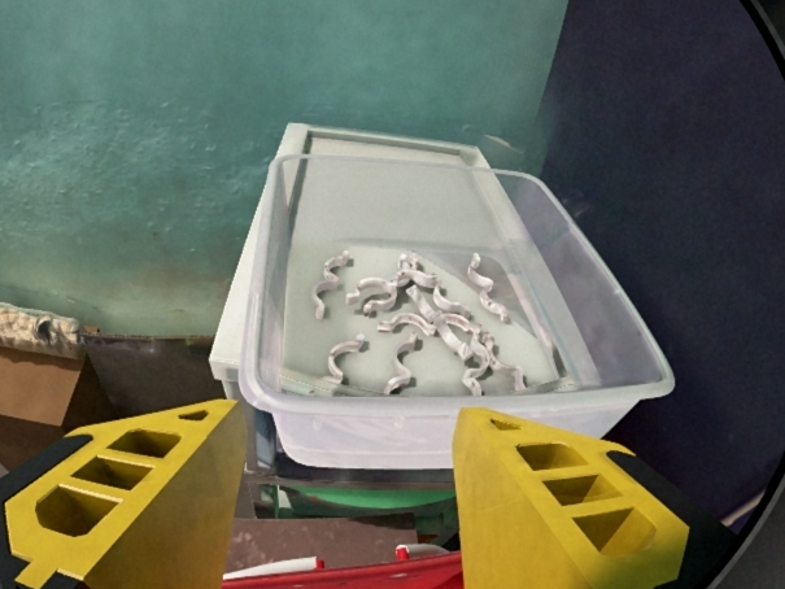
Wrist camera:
Question: Given the wrist camera frame, should the end effector be moved up or down to point directly at the green drawer at <376, 504>?
Answer: down

Question: Please report the distance between the fingertips and the clear plastic tub at <544, 271>. In centimetres, please.
Answer: 28.4 cm

Question: Which is nearer the gripper, the surface at <408, 324> or the surface at <776, 356>?
Answer: the surface at <408, 324>

Question: What forward distance along the gripper's pointing direction separates the fingertips from the green drawer at <376, 504> (centimetres)?
Answer: 17.2 cm

Question: The green drawer at <376, 504> - right of the hand or not? True or false?
Answer: true

